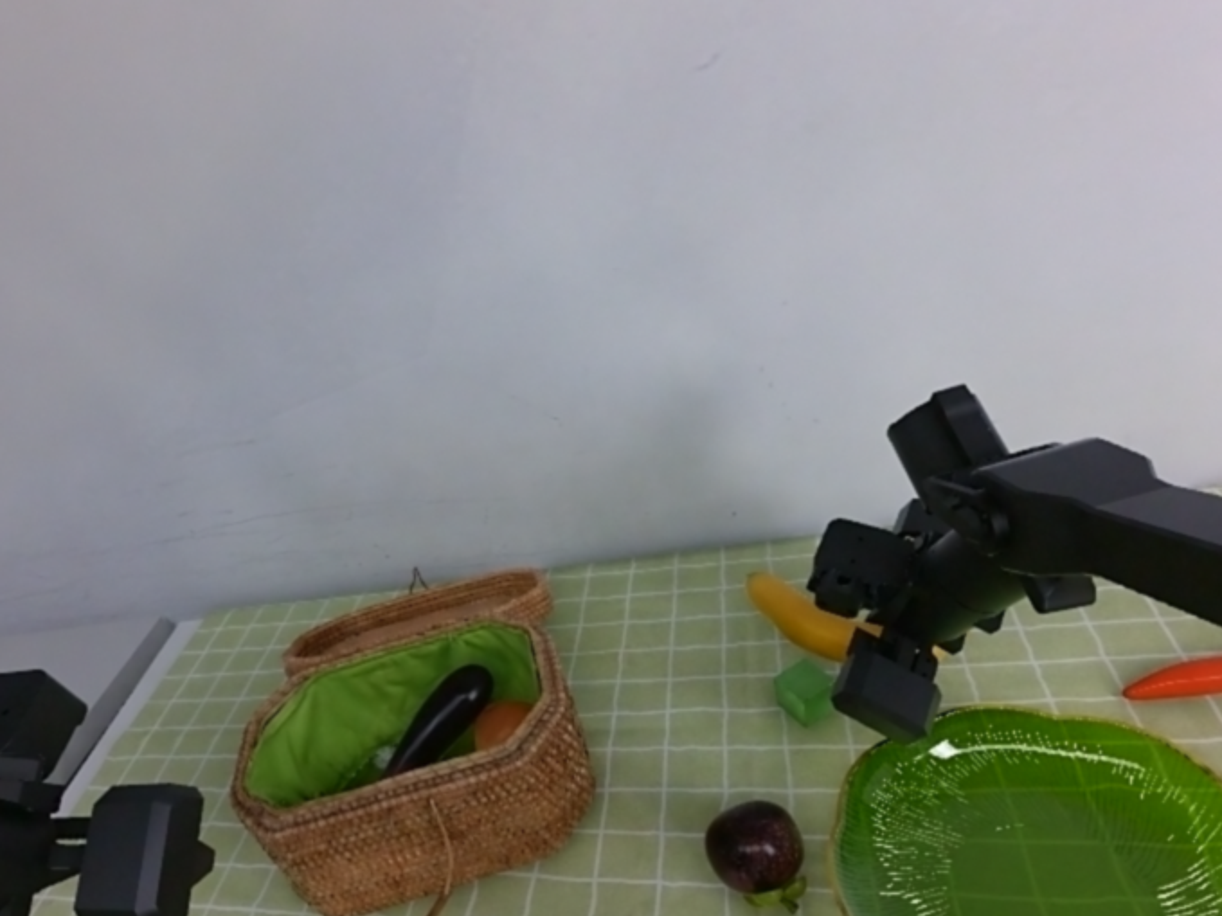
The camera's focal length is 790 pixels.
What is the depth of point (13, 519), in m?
1.020
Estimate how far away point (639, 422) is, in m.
0.785
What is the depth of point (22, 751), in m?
0.366
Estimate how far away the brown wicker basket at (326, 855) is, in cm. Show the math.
True span ≈ 25.2 cm
Opposite edges: (258, 842), (561, 666)
Span in the image = √((561 - 258)² + (842 - 666)²) = 350 px
Depth = focal length × true span / span in the image = 790 × 25.2 / 350 = 56.9 cm
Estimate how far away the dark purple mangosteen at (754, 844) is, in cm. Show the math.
True span ≈ 6.9 cm
Opposite edges: (754, 799), (754, 907)
Span in the image = 907 - 799 = 108 px
Depth = focal length × true span / span in the image = 790 × 6.9 / 108 = 50.5 cm
